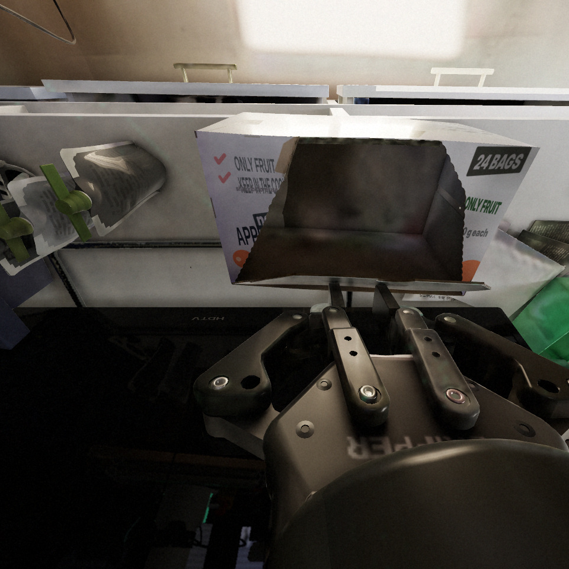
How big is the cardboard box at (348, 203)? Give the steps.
True span ≈ 24.1 cm
Edges: (209, 197), (506, 210)
Apparent span = sqrt((506 - 209)^2 + (210 - 197)^2) = 297 px
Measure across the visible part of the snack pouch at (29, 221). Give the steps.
True span ≈ 7.7 cm
Edges: (8, 183), (47, 253)
Apparent span = sqrt((47 - 8)^2 + (253 - 183)^2) = 80 px
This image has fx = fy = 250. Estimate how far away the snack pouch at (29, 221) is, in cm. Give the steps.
Depth = focal length * true span / apparent span = 250 * 7.7 / 80 = 24.1 cm
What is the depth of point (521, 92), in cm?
45.6
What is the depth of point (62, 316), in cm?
39.9
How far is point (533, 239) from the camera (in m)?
0.36
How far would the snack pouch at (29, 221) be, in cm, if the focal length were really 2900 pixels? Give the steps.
Depth = focal length * true span / apparent span = 2900 * 7.7 / 80 = 279.1 cm
